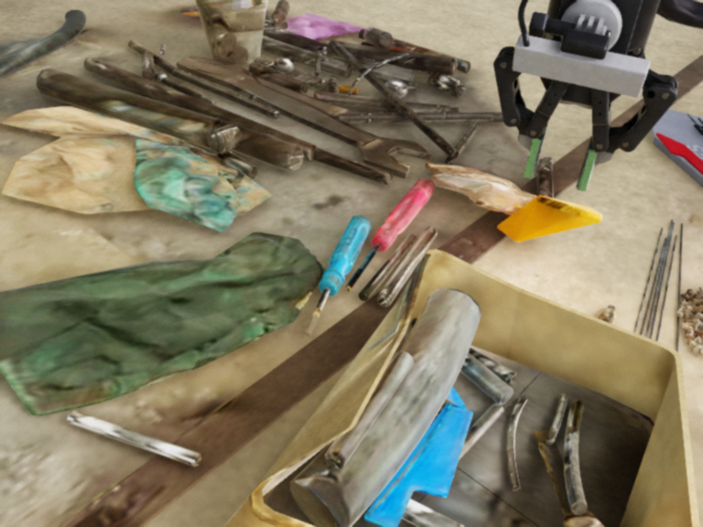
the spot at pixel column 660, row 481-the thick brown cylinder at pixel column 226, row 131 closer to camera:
spot at pixel column 660, row 481
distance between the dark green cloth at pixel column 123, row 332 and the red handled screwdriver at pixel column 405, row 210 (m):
0.311
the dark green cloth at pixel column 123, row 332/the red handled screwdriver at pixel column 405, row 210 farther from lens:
red handled screwdriver
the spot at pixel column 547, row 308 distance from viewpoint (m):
0.550
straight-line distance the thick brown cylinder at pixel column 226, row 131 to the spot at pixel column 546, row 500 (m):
0.536
